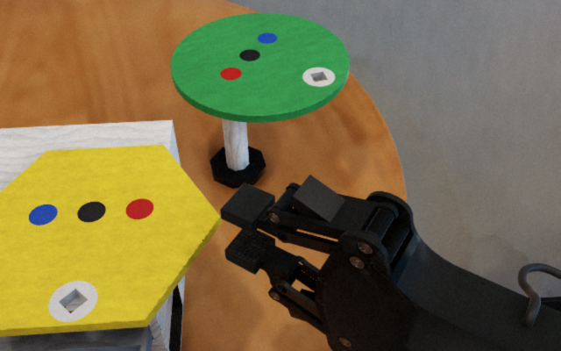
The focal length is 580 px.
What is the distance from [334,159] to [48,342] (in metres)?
0.25

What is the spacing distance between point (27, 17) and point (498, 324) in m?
0.56

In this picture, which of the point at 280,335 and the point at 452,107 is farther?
the point at 452,107

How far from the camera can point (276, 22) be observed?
424 millimetres

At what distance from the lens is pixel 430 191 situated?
0.95 m

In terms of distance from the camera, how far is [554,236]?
3.451ft

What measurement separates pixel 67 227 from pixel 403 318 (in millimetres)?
167

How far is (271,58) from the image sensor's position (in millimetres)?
392

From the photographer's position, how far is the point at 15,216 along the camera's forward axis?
0.29 meters

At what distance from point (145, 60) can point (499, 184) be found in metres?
0.64

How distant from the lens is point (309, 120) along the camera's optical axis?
18.89 inches

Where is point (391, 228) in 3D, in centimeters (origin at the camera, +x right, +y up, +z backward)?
(4.2, -2.0, -22.2)

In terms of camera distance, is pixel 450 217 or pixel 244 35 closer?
pixel 244 35

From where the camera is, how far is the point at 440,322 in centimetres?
21.2

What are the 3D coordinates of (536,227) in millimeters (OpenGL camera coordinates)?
(454, -92, -1031)

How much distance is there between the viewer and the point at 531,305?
20.8 centimetres

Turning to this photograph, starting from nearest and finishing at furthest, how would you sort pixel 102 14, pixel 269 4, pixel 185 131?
1. pixel 185 131
2. pixel 102 14
3. pixel 269 4
